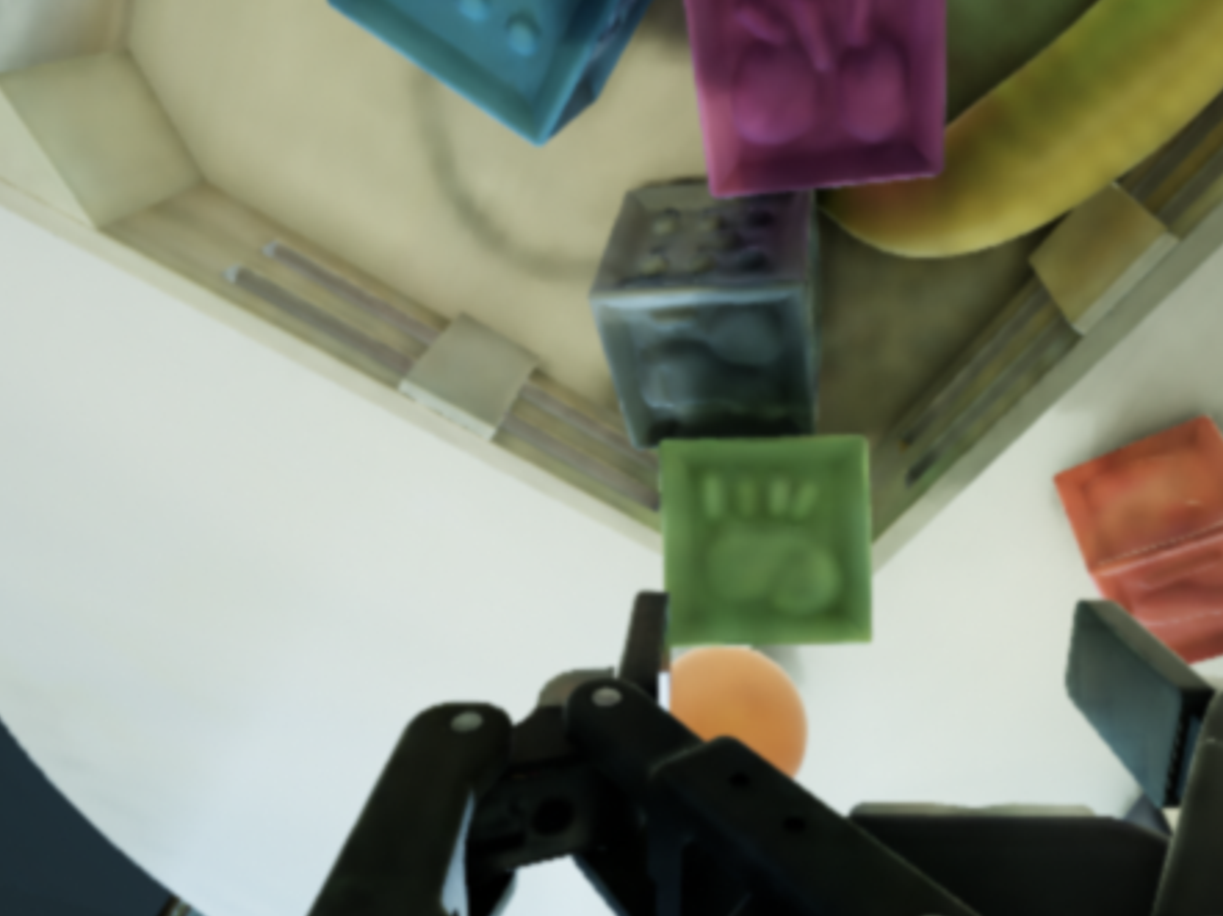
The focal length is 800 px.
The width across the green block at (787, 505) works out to 5 centimetres.
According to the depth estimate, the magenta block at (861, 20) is 17 centimetres from the camera.
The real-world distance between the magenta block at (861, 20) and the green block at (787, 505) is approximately 11 centimetres.
